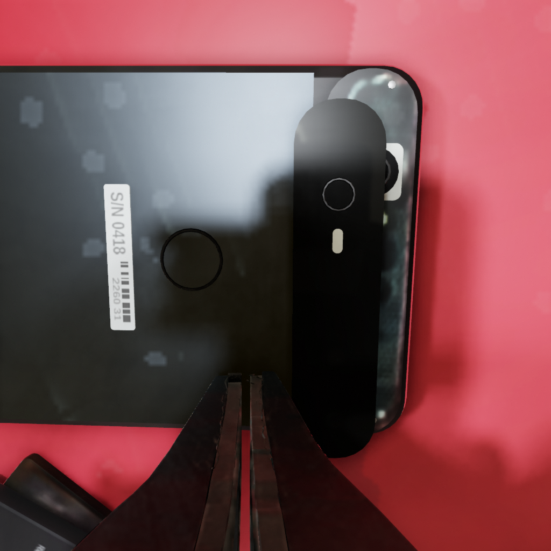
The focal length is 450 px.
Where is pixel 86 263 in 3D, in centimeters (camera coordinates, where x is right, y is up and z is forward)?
(-3.9, 0.2, 9.3)

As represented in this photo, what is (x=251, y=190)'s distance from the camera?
0.090m

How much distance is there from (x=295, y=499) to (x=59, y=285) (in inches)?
2.69

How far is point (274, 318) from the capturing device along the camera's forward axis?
9.4 cm

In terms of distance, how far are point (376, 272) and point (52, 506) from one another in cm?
9.5

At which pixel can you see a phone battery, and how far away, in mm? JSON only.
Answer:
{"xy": [68, 500], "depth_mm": 109}

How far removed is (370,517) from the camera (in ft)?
0.154

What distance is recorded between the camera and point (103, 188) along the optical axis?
91mm

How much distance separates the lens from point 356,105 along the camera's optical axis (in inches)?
3.34

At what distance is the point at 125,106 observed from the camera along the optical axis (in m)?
0.089

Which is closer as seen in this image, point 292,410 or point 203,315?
point 292,410

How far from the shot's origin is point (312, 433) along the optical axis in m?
0.096

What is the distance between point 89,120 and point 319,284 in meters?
0.056

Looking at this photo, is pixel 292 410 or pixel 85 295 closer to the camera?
pixel 292 410

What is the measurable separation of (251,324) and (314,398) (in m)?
0.020

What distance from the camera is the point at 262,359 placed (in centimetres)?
9.5

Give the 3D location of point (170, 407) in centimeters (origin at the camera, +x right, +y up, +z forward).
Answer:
(-2.3, -2.9, 9.8)
